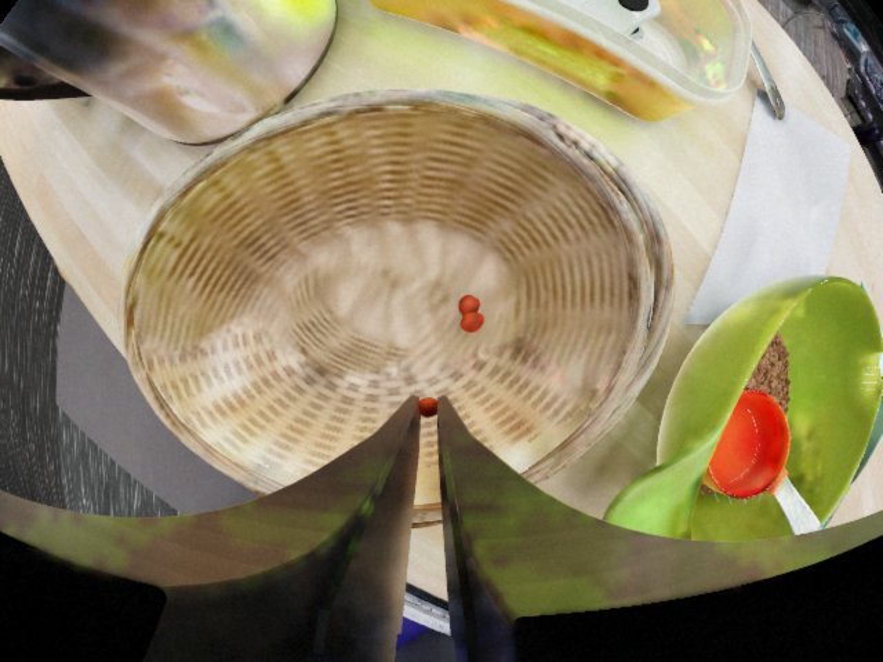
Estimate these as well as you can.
What's the remaining forward stroke to the light brown wicker basket at (362, 219)?
A. 67.9 cm
B. 7.5 cm
C. 15.6 cm
D. 32.6 cm
Answer: B.
How far left/right must the TCP travel to sit in line with the light brown wicker basket at (362, 219)?
A. 2.9 cm to the left
B. 2.9 cm to the right
Answer: A.
